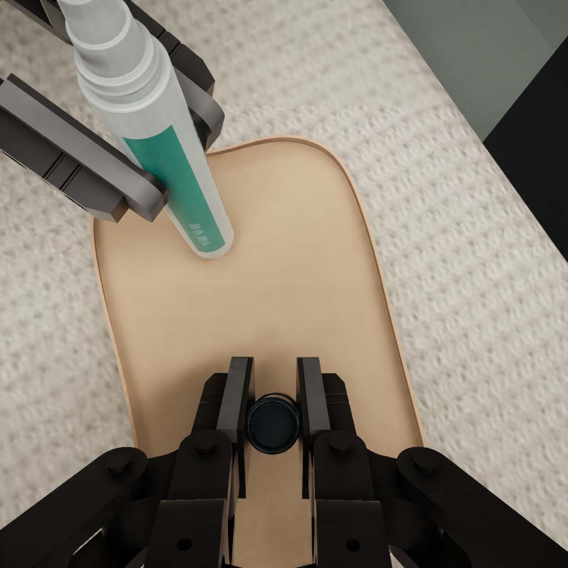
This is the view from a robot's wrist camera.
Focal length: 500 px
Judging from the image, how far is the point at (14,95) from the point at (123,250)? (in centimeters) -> Somewhere around 9.1 cm.
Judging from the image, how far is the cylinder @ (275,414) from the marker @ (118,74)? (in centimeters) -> Somewhere around 8.6 cm.
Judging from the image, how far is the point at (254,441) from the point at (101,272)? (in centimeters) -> Somewhere around 9.7 cm.
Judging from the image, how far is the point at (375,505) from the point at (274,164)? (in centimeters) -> Somewhere around 13.7 cm.
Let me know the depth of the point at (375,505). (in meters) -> 0.093 m.
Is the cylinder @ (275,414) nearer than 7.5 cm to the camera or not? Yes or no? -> No.
